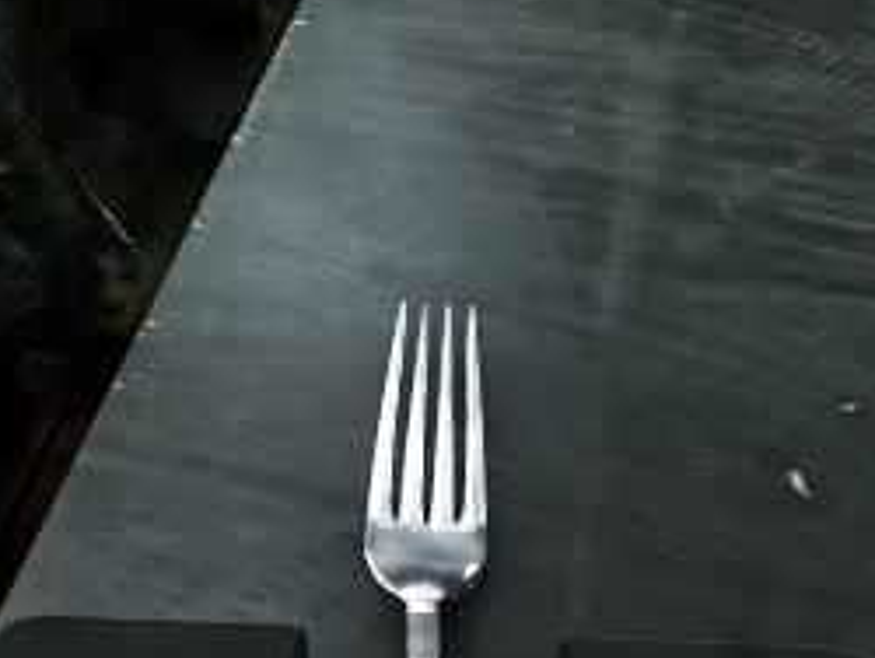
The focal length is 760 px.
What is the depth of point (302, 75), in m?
0.267
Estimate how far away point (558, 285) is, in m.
0.226
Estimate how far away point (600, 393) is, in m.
0.207
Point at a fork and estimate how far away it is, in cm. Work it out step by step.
Pixel: (428, 551)
Edges: (364, 551), (486, 551)
Size in the image = 486 - 364 = 122 px
Physical size ~ 2.7 cm
Depth = focal length * physical size / size in the image = 760 * 2.7 / 122 = 16.8 cm
